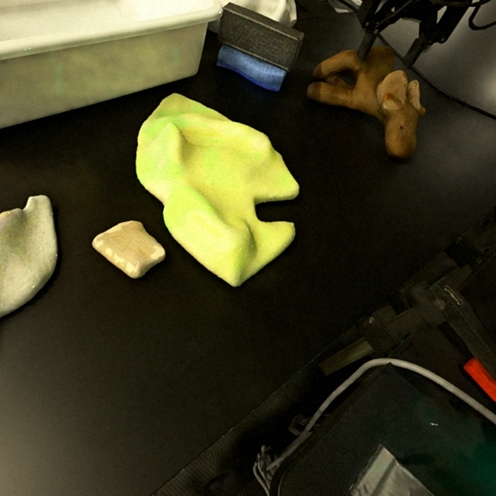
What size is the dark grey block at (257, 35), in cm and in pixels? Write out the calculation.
Actual size ~ 12.9 cm
Edges: (220, 19), (298, 53)
Apparent size = sqrt((298 - 220)**2 + (53 - 19)**2) = 85 px
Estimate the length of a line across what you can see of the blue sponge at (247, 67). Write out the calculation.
Actual size ~ 10.9 cm
Edges: (218, 55), (282, 82)
Apparent size = sqrt((282 - 218)**2 + (82 - 55)**2) = 69 px
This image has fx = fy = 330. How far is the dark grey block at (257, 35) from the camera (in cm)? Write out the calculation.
Depth = focal length * actual size / apparent size = 330 * 12.9 / 85 = 50.1 cm
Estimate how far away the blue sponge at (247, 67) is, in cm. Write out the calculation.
Depth = focal length * actual size / apparent size = 330 * 10.9 / 69 = 52.1 cm
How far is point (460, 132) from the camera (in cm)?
61.3
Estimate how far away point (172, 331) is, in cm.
29.6
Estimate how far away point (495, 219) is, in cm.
159.3
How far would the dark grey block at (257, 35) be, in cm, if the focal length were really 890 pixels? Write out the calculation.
Depth = focal length * actual size / apparent size = 890 * 12.9 / 85 = 135.1 cm
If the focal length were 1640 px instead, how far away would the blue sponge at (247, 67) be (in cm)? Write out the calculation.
Depth = focal length * actual size / apparent size = 1640 * 10.9 / 69 = 259.1 cm
